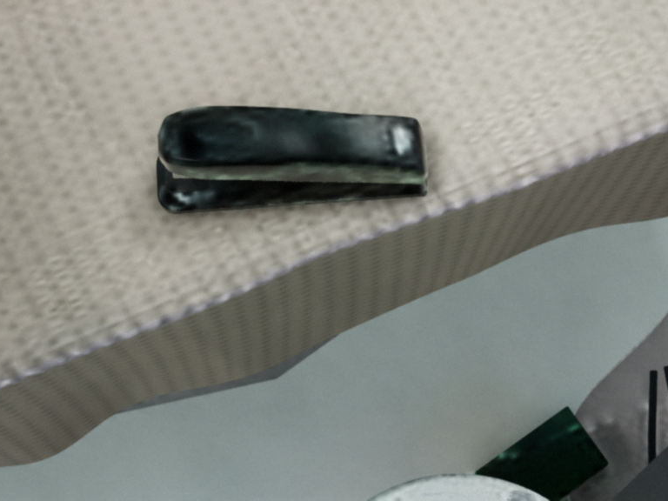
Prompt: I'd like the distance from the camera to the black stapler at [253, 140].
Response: 597 mm

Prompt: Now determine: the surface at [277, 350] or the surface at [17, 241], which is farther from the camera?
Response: the surface at [277, 350]

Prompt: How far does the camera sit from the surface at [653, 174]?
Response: 721 mm

